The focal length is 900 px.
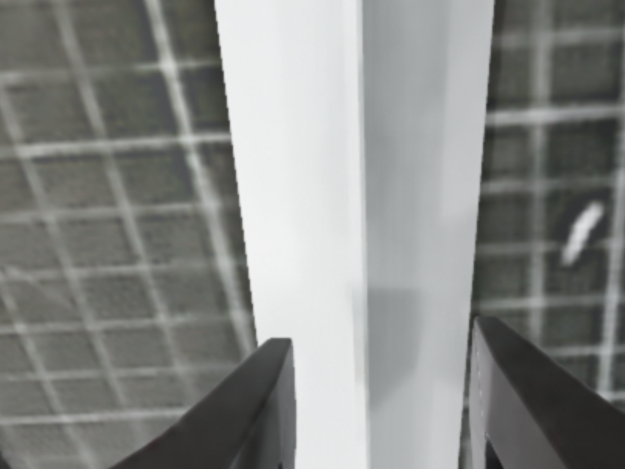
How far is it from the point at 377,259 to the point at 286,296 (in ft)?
0.04

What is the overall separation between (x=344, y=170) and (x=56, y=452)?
0.08 metres

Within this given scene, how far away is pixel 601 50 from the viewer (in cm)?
9.5

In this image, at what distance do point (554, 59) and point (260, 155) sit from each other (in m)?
0.04

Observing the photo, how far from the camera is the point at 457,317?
4.72 inches

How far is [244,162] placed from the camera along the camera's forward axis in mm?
105

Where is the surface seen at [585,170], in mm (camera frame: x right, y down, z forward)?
(33, -8, 105)

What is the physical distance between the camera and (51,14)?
0.10 metres

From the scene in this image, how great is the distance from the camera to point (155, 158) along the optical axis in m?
0.11

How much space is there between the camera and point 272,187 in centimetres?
10.7

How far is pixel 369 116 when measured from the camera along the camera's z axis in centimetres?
10.0

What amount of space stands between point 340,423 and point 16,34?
0.07 meters

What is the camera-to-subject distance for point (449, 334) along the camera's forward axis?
122 mm

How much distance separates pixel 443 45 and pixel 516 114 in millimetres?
14

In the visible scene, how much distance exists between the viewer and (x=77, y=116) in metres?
0.11

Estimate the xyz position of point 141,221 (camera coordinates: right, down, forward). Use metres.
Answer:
(-0.022, -0.002, 0.116)

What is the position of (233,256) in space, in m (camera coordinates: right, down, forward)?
(-0.010, 0.003, 0.119)
